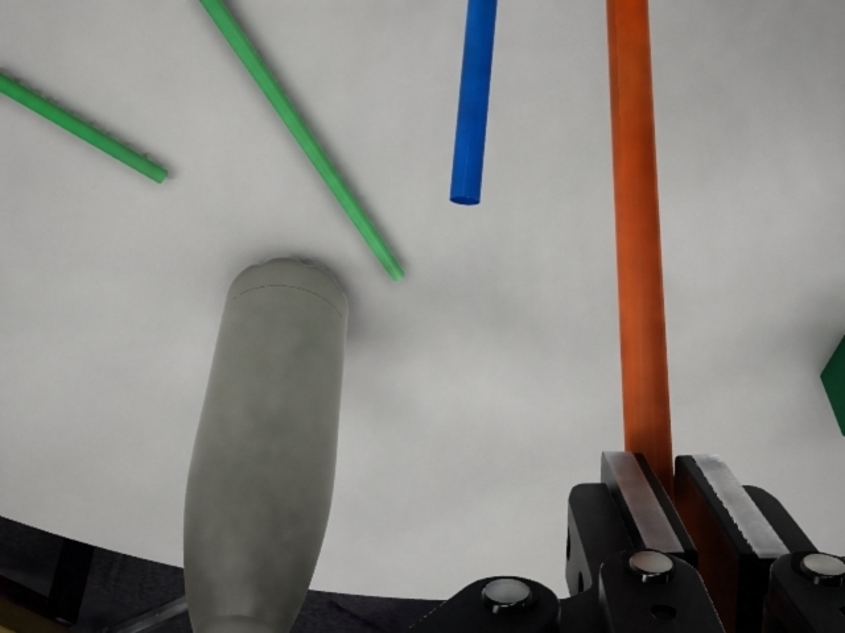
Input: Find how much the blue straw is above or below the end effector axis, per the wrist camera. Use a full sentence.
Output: To bring the jaws onto the blue straw vertically in the wrist view, the gripper should travel 5.1 cm up.
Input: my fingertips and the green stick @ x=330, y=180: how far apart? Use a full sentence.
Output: From the fingertips, the distance to the green stick @ x=330, y=180 comes to 35.3 cm.
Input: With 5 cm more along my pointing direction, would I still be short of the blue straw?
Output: Yes.
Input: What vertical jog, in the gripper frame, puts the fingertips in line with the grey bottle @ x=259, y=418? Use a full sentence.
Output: The gripper's vertical error to the grey bottle @ x=259, y=418, expressed in its own frame, is 8.2 cm down.
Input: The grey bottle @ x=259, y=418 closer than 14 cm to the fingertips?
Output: No.
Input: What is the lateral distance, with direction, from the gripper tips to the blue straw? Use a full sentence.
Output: Compared with the fingertips, the blue straw sits off to the side by 2.8 cm to the left.
